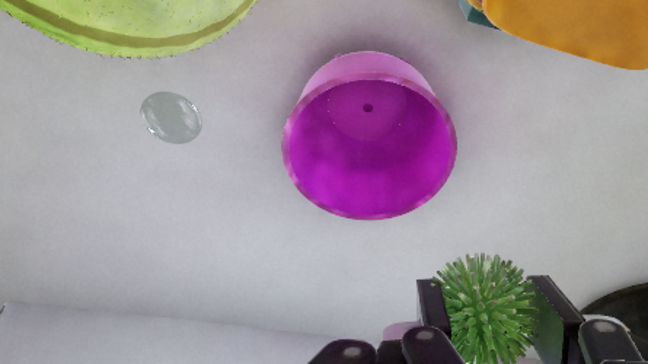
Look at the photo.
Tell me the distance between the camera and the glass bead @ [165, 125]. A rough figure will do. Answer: 19 cm
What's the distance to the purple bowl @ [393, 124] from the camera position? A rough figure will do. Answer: 20 cm
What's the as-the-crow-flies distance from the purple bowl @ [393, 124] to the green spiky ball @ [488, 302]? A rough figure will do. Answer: 8 cm
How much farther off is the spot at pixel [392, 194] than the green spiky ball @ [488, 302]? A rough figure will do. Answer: 5 cm
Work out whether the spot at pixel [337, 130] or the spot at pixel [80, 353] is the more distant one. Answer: the spot at pixel [80, 353]
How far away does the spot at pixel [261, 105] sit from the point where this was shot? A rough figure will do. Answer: 20 cm
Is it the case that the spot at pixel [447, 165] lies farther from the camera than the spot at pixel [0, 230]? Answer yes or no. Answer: no
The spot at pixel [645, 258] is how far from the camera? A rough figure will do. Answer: 24 cm
